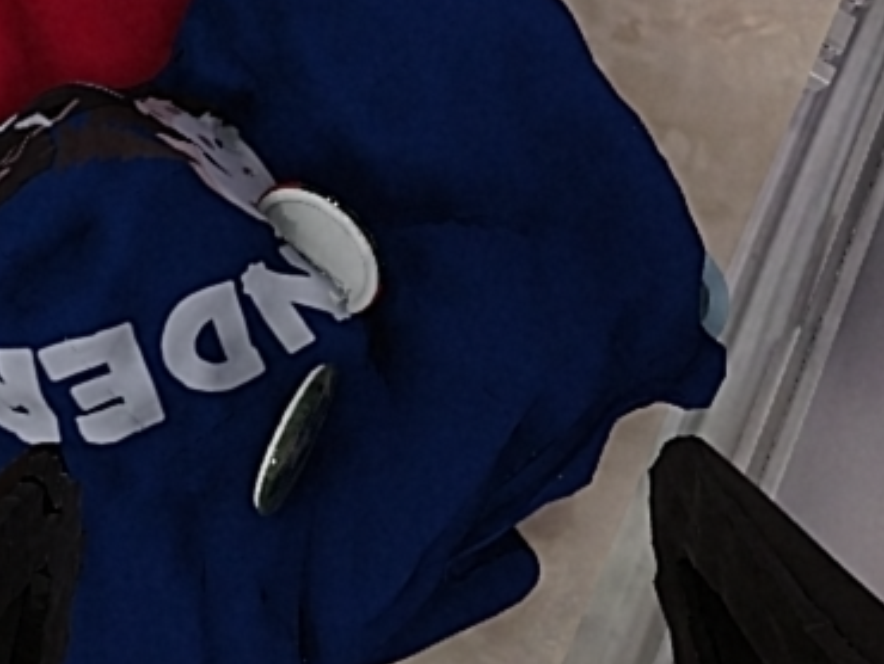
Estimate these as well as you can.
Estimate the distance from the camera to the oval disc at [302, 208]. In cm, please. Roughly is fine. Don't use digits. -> twenty-one centimetres
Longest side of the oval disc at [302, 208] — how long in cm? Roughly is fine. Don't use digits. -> four centimetres
